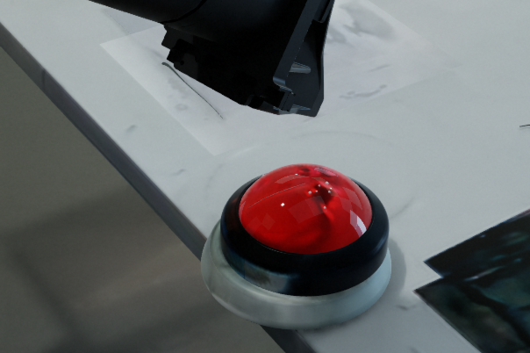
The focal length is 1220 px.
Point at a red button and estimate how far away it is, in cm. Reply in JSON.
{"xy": [295, 256], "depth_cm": 70.6}
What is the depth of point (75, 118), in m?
0.909
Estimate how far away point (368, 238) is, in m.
0.724
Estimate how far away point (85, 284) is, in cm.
182.2
